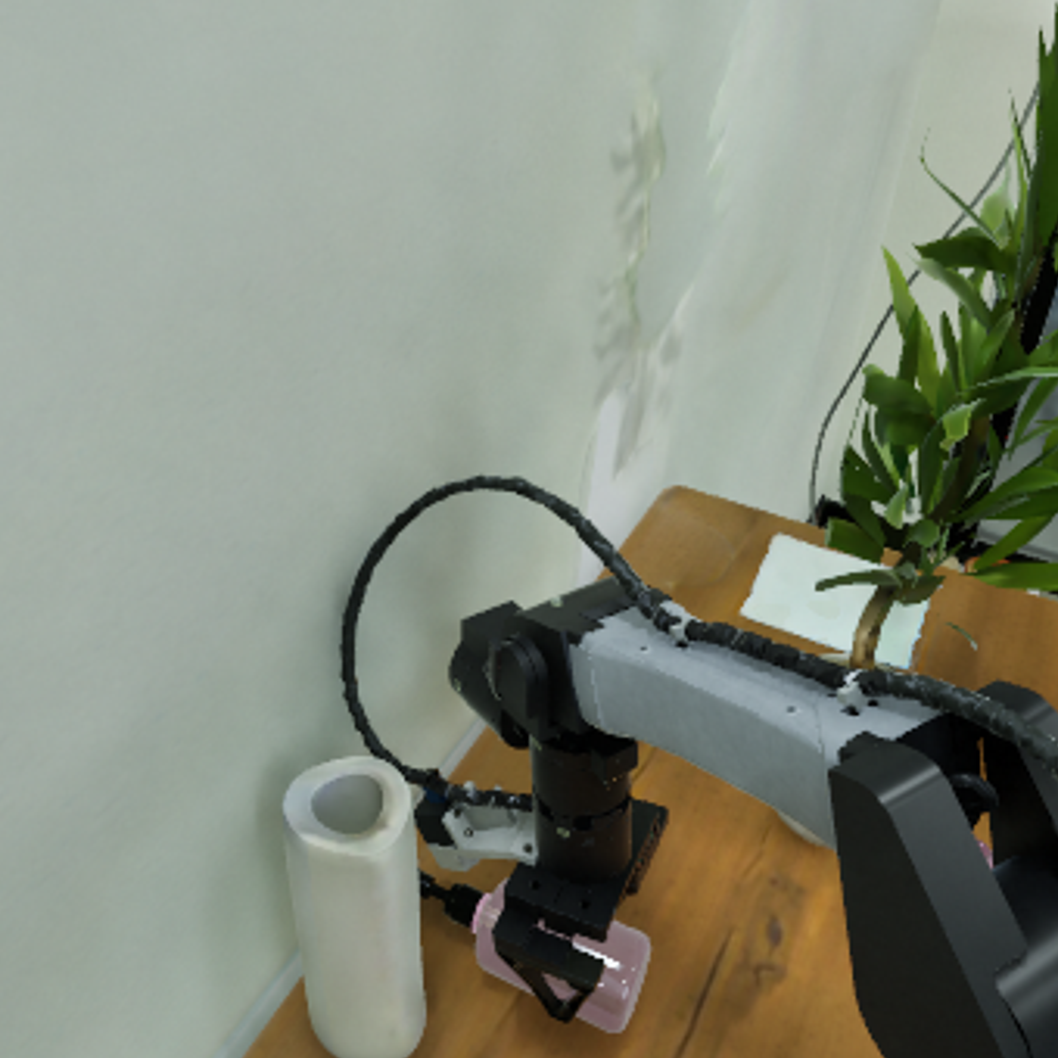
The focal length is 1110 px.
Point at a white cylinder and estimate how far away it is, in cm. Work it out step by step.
Position in the image: (337, 931)
Endpoints: (295, 916), (419, 908)
Size in pixels = √((419 − 295)² + (916 − 908)²) = 124 px
Real size ≈ 7.3 cm
Depth = focal length × real size / size in pixels = 1110 × 7.3 / 124 = 65.3 cm
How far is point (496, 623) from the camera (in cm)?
68.2
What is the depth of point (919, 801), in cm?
37.6
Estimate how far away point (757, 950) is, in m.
0.778
